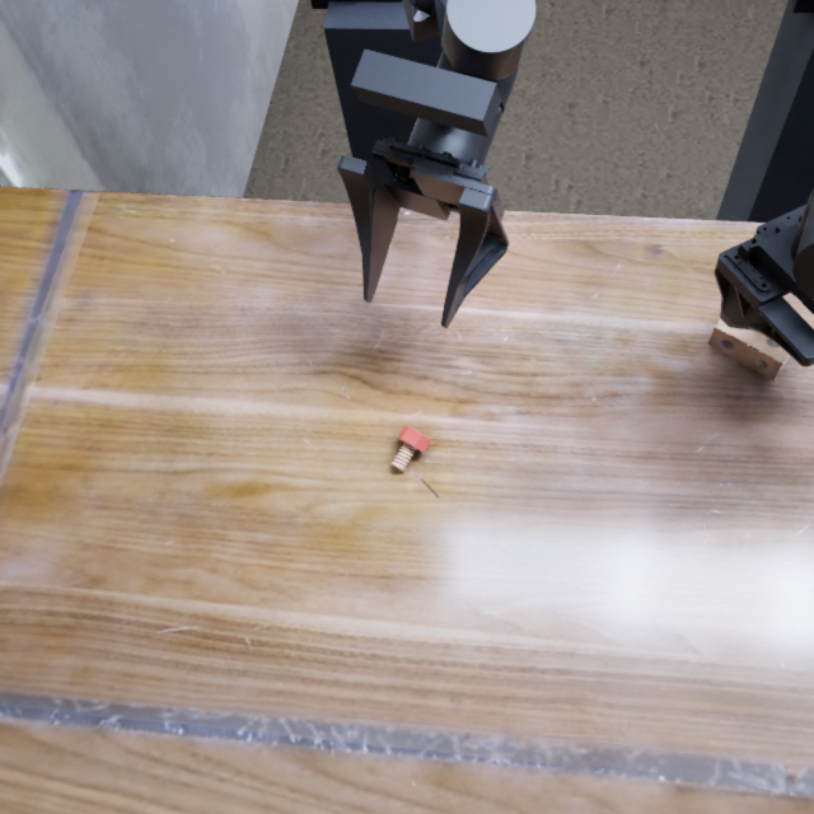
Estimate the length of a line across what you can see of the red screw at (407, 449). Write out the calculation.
True span ≈ 3.4 cm
Opposite edges: (397, 467), (418, 432)
Apparent span = sqrt((418 - 397)^2 + (467 - 432)^2) = 41 px
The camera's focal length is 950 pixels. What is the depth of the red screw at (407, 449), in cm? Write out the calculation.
Distance from the camera = focal length * true span / apparent span = 950 * 3.4 / 41 = 78.8 cm
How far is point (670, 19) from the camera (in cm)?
211.7
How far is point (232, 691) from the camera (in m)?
0.725
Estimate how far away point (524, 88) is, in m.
2.073
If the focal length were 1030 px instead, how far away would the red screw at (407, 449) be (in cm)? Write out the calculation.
Distance from the camera = focal length * true span / apparent span = 1030 * 3.4 / 41 = 85.4 cm
